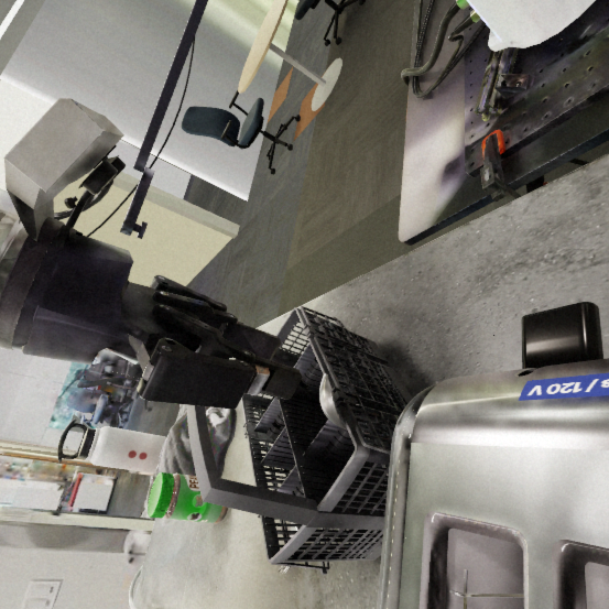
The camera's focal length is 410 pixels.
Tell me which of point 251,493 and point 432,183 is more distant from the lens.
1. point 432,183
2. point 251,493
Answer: 1.
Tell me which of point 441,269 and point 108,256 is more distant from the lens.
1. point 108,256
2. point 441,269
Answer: 2.
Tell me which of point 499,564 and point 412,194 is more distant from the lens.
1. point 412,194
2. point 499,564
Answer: 1.
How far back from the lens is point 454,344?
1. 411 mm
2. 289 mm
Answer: 1.
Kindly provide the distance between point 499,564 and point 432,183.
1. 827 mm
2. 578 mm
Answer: 2.
